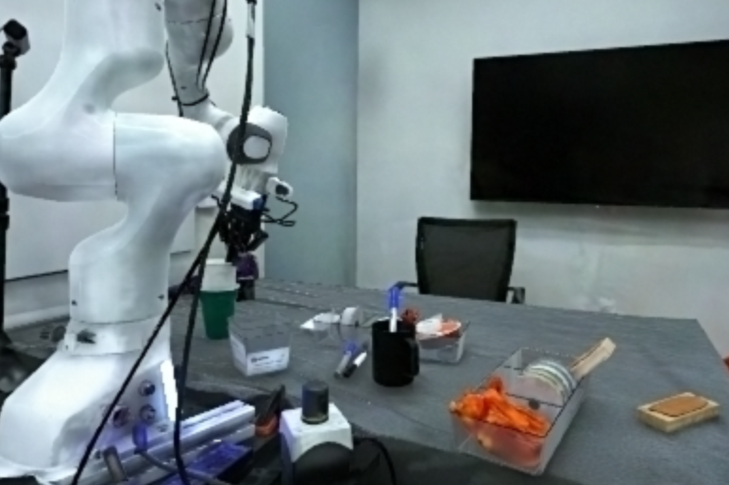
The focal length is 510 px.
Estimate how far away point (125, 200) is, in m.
0.611
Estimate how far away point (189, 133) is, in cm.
61.7
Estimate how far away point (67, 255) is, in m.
1.347
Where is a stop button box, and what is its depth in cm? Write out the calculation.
Pixel: (306, 434)
Opposite edges: (306, 382), (330, 478)
Apparent span = sqrt((330 - 306)**2 + (478 - 382)**2) = 99 px
Actual span ~ 11.9 cm
Distance from the camera = focal length * actual span / apparent span = 510 * 11.9 / 99 = 61.3 cm
